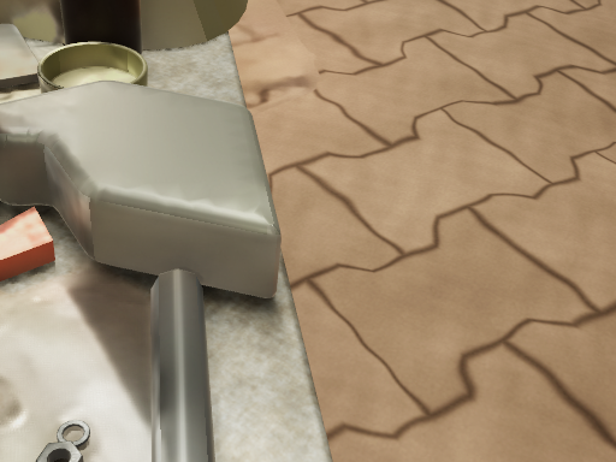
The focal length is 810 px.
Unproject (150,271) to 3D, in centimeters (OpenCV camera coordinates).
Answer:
(-7.0, 1.8, 35.9)

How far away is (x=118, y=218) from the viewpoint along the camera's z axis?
1.125 ft

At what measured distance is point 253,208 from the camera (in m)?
0.339

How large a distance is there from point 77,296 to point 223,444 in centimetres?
10.0

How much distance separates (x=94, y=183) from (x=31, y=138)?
49 mm

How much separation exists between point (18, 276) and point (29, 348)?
0.146ft

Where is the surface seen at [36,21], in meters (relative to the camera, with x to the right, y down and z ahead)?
(-0.177, -0.137, 0.526)

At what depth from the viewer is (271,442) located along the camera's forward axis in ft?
0.994

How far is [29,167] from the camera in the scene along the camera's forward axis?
37.7cm

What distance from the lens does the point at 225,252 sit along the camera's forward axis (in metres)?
0.342

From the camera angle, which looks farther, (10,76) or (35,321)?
(10,76)

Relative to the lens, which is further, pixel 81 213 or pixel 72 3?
pixel 72 3

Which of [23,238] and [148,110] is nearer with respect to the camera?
[23,238]

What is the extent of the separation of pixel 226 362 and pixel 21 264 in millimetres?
104

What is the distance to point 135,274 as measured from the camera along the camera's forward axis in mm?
366

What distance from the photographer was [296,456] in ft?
0.981

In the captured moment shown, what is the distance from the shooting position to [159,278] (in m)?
0.337

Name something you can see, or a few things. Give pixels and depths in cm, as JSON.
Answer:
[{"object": "grey casting", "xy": [94, 146], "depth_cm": 36.3}, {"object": "long steel bar", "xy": [169, 329], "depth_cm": 31.4}]
